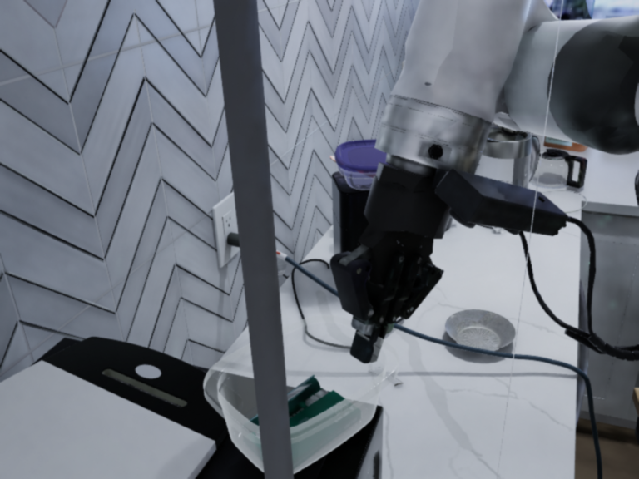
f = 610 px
the long blue-grey cable at (572, 367) z distance from camera: 107.7 centimeters
depth excess of the surface at (200, 283) over the surface at (418, 41): 58.4 centimeters
camera range to the grey dish at (497, 332): 120.2 centimeters
distance the long blue-grey cable at (572, 367) to the grey dish at (497, 332): 16.3 centimeters
the surface at (210, 162) camera depth: 103.6 centimeters
range to the surface at (442, 249): 152.7 centimeters
